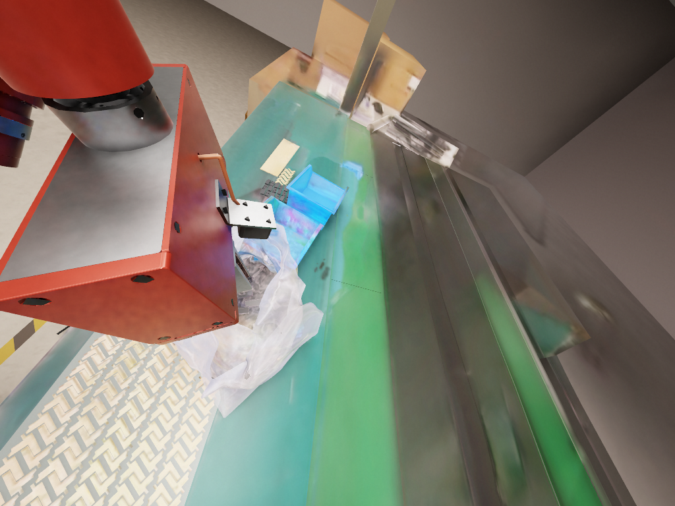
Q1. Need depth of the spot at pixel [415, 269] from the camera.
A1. 619 millimeters

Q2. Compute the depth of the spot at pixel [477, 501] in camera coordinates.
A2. 344 millimeters

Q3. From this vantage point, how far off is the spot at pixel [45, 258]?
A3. 60 millimeters

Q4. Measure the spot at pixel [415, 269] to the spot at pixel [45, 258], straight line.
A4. 646 millimeters

